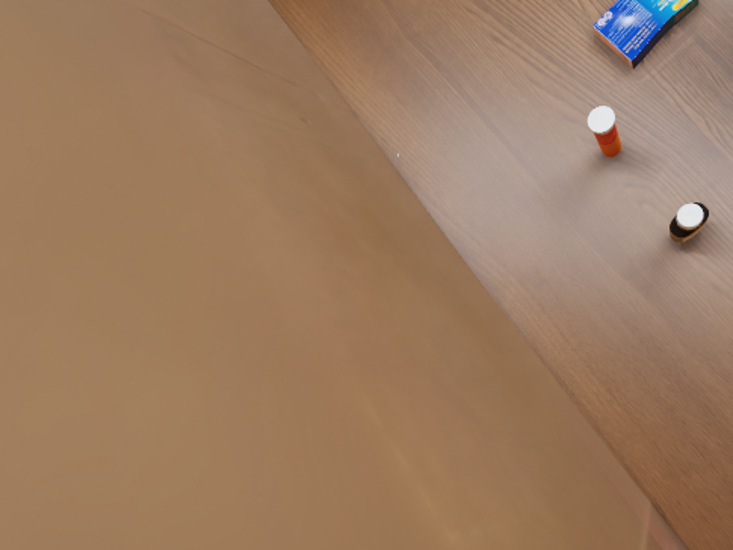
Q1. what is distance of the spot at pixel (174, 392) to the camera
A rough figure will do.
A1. 34 cm.

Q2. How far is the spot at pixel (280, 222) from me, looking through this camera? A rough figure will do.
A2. 57 cm.

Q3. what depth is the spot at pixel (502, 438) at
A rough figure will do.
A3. 58 cm.

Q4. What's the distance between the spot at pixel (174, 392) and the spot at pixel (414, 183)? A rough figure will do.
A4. 70 cm.

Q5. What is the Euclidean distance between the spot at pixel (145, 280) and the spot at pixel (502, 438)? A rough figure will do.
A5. 39 cm.

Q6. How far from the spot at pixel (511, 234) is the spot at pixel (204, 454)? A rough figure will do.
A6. 66 cm.

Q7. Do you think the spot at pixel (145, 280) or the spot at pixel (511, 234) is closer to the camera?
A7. The spot at pixel (145, 280).

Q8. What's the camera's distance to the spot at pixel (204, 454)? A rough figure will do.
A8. 32 cm.

